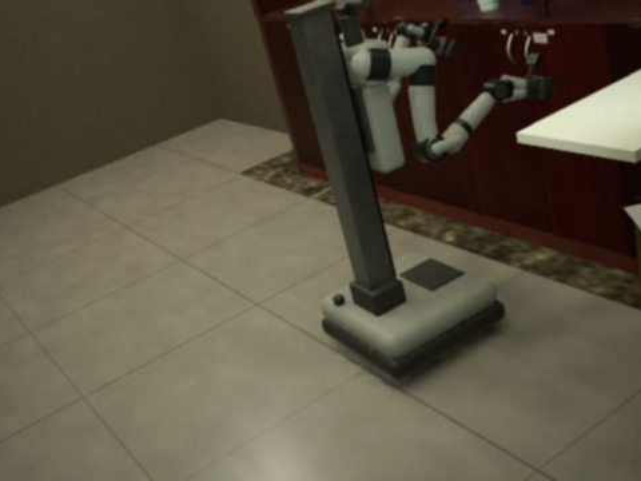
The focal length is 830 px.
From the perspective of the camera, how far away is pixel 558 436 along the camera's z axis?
2.337 m

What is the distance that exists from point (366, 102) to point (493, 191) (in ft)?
3.651

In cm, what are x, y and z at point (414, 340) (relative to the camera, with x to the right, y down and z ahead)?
(30.6, 32.3, 267.5)

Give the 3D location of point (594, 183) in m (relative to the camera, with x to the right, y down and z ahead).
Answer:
(0.996, -0.206, 2.975)

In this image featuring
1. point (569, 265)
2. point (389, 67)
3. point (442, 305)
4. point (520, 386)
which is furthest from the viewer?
point (569, 265)

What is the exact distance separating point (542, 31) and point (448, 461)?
1518 mm

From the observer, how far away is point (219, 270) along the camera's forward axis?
3956mm

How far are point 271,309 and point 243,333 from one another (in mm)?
186

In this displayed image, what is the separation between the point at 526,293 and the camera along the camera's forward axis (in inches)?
121.03

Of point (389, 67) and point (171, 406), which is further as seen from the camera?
point (171, 406)

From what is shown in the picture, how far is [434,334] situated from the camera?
2.718 meters

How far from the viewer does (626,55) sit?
8.606ft

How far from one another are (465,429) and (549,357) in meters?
0.424

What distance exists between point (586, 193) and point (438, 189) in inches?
35.19

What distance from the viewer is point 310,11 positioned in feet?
7.902

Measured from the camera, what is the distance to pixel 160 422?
290.9cm

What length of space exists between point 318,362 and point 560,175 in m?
1.150

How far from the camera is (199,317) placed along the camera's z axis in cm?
356.7

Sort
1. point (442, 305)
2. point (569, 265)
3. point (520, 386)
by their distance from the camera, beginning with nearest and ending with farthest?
point (520, 386), point (442, 305), point (569, 265)

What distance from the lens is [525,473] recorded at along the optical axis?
2.238m

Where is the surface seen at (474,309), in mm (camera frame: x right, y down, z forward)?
(521, 233, 2779)

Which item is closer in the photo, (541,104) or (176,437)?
(176,437)
